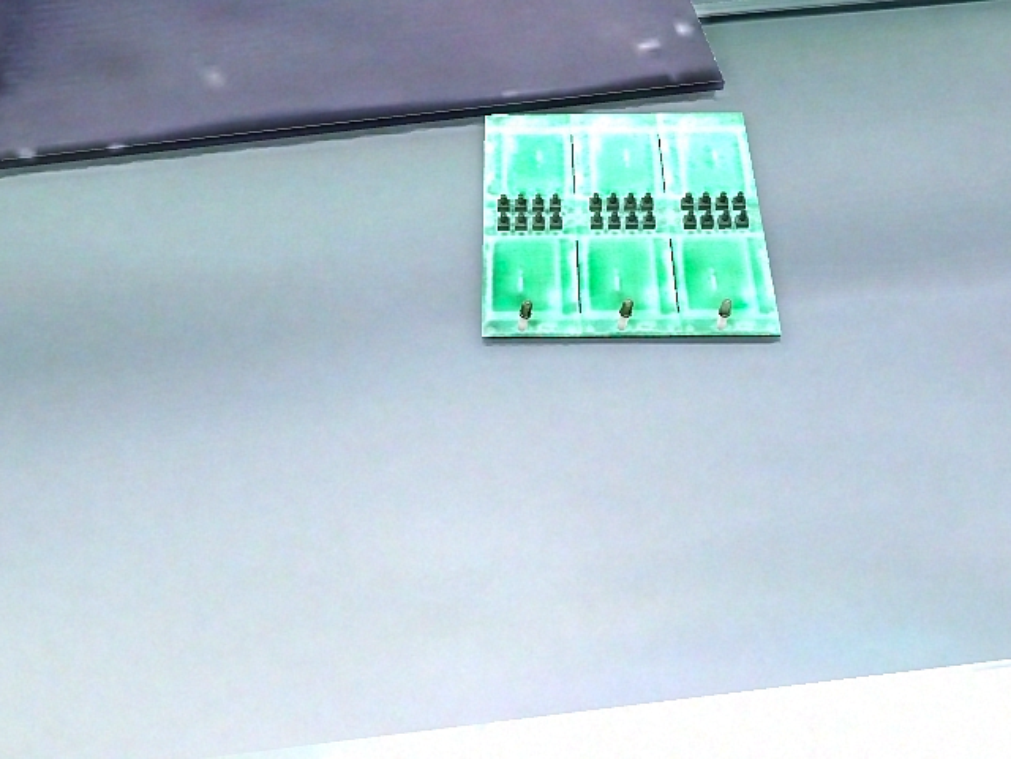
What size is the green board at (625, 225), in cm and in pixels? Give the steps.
True span ~ 13.6 cm
Endpoints: (483, 227), (761, 224)
Span in the image = sqrt((761 - 483)**2 + (227 - 224)**2) = 278 px
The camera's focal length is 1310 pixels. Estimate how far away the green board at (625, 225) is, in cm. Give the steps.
Depth = focal length * true span / span in the image = 1310 * 13.6 / 278 = 64.1 cm
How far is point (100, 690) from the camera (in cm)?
49.7
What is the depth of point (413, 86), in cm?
70.4
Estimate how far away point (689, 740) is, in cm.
47.4
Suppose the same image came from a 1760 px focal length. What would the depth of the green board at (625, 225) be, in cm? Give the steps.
Depth = focal length * true span / span in the image = 1760 * 13.6 / 278 = 86.1 cm
